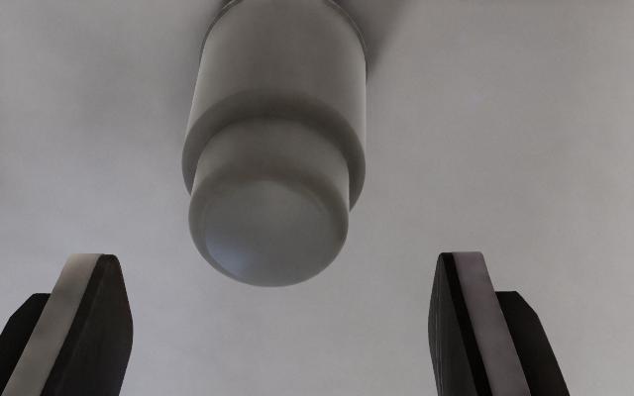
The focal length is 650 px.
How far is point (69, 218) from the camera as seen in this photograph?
0.673 feet

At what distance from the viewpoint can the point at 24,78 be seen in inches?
6.98

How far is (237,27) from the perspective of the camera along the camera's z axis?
0.149 metres

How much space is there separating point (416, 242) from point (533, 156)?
0.149ft

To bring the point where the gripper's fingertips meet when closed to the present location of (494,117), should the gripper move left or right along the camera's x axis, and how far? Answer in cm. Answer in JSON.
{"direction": "right", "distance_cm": 5.7}

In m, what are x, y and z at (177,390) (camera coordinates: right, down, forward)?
(-0.054, 0.075, 0.254)

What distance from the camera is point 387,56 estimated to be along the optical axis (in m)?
0.174

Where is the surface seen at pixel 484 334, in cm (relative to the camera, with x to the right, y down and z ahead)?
(2.3, 1.9, 8.9)

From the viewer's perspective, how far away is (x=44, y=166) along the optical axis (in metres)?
0.194

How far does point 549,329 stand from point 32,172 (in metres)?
0.182

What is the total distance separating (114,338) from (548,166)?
13.9cm

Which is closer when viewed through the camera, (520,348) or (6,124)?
(520,348)

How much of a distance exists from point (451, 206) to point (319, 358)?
0.268 feet

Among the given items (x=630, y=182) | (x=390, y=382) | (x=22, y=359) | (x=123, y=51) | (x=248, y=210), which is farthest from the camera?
(x=390, y=382)

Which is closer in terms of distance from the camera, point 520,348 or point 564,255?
point 520,348

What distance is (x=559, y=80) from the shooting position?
0.583 feet

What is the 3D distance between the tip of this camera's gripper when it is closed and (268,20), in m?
0.063

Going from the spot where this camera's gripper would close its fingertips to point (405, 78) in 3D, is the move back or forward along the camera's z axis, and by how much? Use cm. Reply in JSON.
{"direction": "forward", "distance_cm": 6.3}

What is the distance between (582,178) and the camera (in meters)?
0.196

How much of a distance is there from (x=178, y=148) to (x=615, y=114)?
0.125 meters

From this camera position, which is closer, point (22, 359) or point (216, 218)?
point (22, 359)

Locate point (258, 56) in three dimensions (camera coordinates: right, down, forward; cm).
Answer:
(-1.2, -2.9, 13.3)

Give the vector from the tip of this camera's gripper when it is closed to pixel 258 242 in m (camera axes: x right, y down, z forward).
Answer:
(-0.004, -0.005, 0.001)

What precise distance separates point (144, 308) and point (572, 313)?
15.1 cm

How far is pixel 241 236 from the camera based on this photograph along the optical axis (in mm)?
115

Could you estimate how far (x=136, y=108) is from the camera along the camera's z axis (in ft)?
0.599

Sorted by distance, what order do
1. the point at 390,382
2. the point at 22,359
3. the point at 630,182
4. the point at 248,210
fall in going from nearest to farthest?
the point at 22,359 < the point at 248,210 < the point at 630,182 < the point at 390,382
